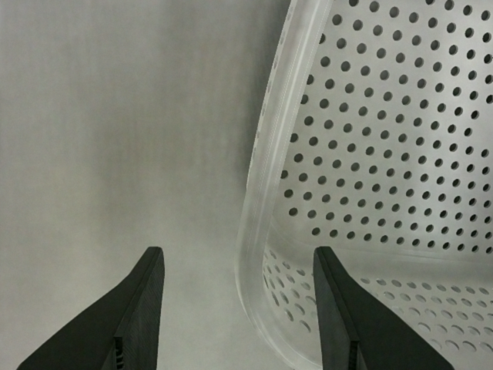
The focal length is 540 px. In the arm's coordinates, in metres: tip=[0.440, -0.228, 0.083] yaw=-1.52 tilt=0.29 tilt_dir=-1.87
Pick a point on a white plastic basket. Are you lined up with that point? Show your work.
White plastic basket: pixel (253, 243)
Spot straight below the gripper: (191, 183)
Offset right in the image ≈ 0.008 m
Offset up in the image ≈ 0.011 m (measured parallel to the ground, though from here the point appears below the landing spot)
Image right, in the arm's axes = (cos(yaw), sin(yaw)) = (cos(-1.52), sin(-1.52)) = (0.051, -0.999)
Image up, in the arm's axes = (-sin(yaw), cos(yaw)) = (0.999, 0.051)
Move = offset right × image right + offset up × image up = 0.008 × (0.051, -0.999) + 0.011 × (0.999, 0.051) = (0.011, -0.007) m
Goal = tip + move = (0.440, -0.228) + (0.011, -0.007) = (0.451, -0.235) m
Distance to move = √(0.011² + (-0.007)²) = 0.013 m
Lined up (within 0.02 m)? 0.013 < 0.02, so yes
